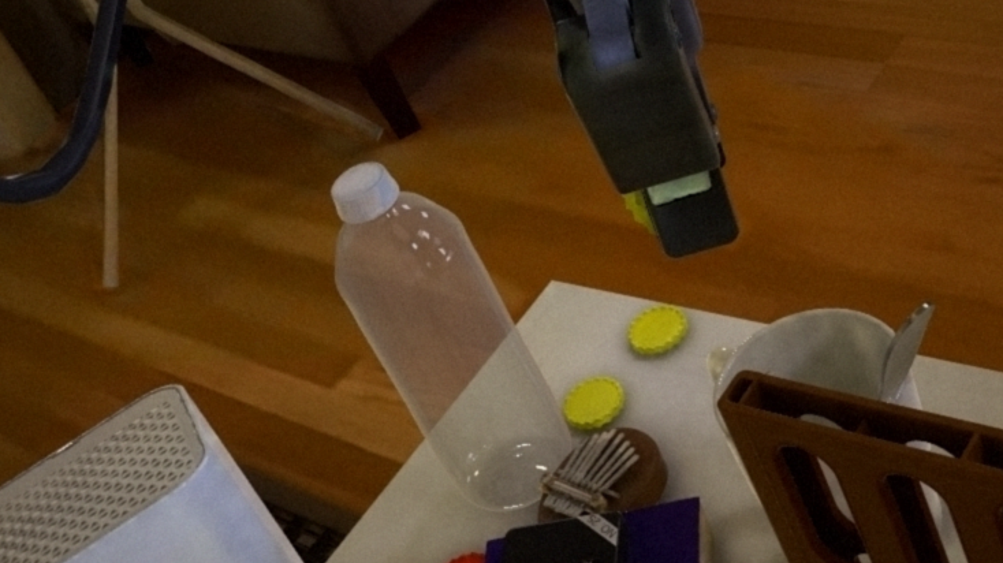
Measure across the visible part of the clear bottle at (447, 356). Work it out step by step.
Physical span ≈ 6.3 cm
Opposite edges: (395, 386), (513, 321)
Span in pixels = sqrt((513 - 395)^2 + (386 - 321)^2) = 135 px
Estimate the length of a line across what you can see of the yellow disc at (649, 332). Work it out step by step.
Physical span ≈ 3.2 cm
Opposite edges: (630, 340), (685, 318)
Span in pixels = sqrt((685 - 630)^2 + (340 - 318)^2) = 59 px
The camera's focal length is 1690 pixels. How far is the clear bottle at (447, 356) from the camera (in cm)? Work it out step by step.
Depth = focal length * physical span / span in pixels = 1690 * 6.3 / 135 = 78.9 cm
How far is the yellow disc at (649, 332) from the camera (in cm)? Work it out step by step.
Depth = focal length * physical span / span in pixels = 1690 * 3.2 / 59 = 91.7 cm
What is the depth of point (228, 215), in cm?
237.4
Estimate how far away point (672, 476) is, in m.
0.814
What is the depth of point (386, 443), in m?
1.876
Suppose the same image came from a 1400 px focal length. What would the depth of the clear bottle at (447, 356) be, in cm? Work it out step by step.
Depth = focal length * physical span / span in pixels = 1400 * 6.3 / 135 = 65.3 cm
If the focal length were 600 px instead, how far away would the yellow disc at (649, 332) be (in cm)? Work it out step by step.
Depth = focal length * physical span / span in pixels = 600 * 3.2 / 59 = 32.5 cm
